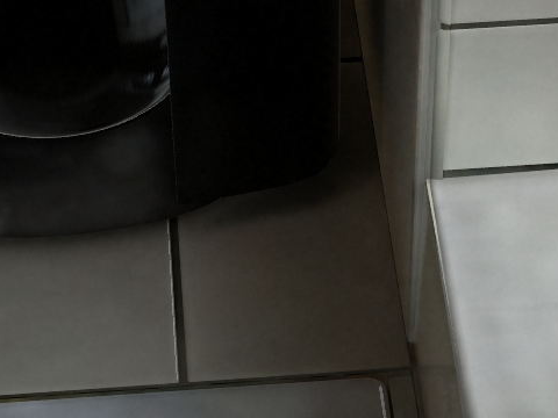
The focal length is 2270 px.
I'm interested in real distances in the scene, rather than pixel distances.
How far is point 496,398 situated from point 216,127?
185mm

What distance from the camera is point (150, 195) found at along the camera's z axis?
2.849 ft

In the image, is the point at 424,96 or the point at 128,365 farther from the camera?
the point at 128,365

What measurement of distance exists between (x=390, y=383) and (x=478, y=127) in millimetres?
117

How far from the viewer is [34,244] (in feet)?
2.87

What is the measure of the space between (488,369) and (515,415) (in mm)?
20

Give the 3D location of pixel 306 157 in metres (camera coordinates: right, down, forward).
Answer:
(0.010, -0.020, 0.861)

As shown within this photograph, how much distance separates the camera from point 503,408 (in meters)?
0.70

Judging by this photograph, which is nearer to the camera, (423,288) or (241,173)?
(423,288)

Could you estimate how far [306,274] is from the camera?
86.0 cm

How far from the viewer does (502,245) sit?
2.451 ft

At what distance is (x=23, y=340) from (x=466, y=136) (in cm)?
19.1

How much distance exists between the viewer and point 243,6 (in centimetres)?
79.8

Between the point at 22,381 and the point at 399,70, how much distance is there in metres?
0.18

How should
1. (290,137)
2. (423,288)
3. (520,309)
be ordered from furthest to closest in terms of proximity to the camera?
(290,137), (423,288), (520,309)

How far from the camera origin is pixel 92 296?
854 millimetres

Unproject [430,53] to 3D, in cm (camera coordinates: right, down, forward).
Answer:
(4.9, -5.0, 73.2)

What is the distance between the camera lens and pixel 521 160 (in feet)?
2.52

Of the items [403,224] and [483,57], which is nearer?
[483,57]

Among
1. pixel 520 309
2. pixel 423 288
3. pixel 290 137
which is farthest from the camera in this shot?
pixel 290 137

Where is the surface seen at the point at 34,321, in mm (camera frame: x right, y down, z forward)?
(-91, 42, 845)

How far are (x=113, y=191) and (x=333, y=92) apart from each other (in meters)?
0.09

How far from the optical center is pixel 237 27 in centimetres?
80.4
